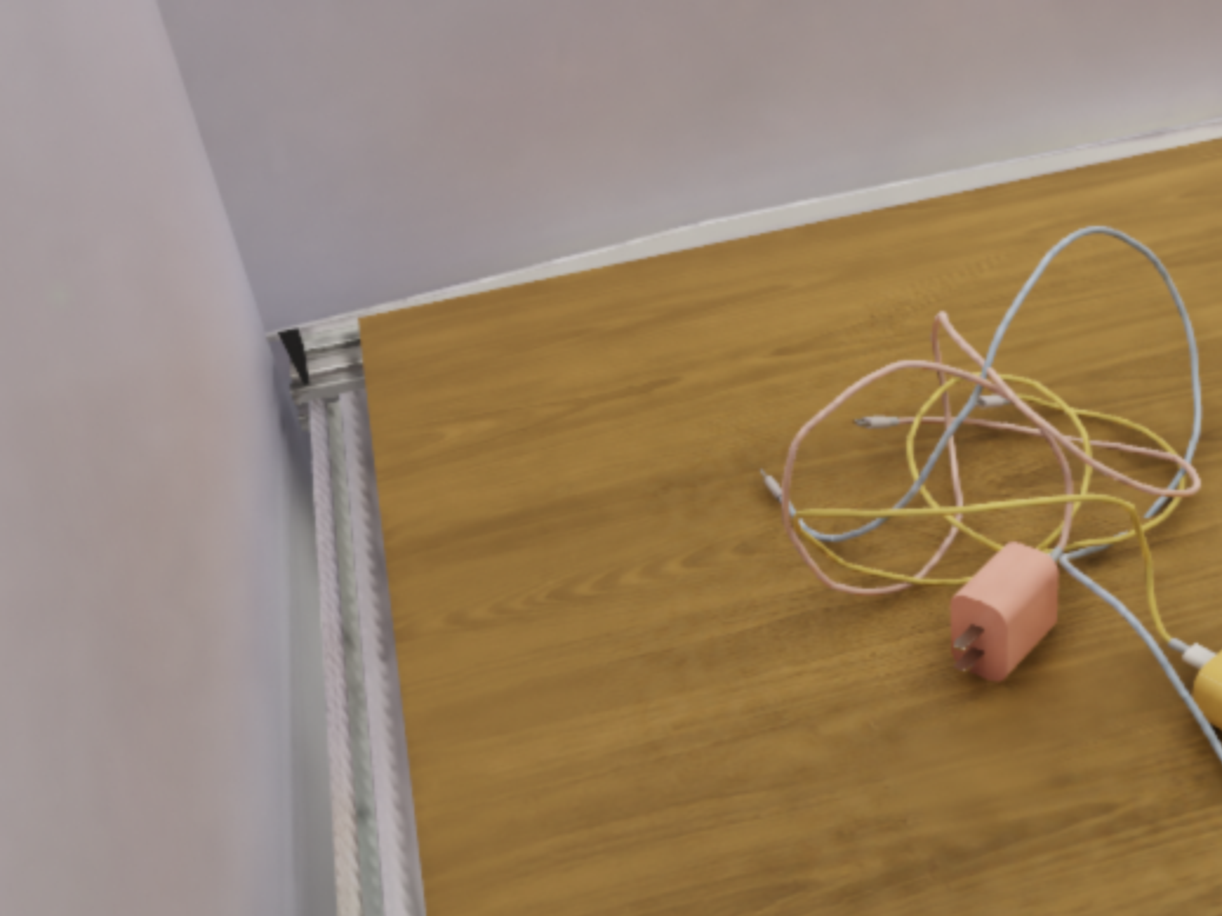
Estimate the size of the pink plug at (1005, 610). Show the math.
True size ≈ 6.0 cm
Endpoints: (956, 660), (1054, 561)
Size in pixels = sqrt((1054 - 956)^2 + (660 - 561)^2) = 139 px
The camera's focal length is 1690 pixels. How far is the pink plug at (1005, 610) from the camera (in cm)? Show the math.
Distance = focal length * true size / size in pixels = 1690 * 6.0 / 139 = 72.9 cm
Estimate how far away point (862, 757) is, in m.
0.71
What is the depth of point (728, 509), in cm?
85.2
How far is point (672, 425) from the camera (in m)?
0.92
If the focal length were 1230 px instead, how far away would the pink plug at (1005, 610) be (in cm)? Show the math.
Distance = focal length * true size / size in pixels = 1230 * 6.0 / 139 = 53.1 cm
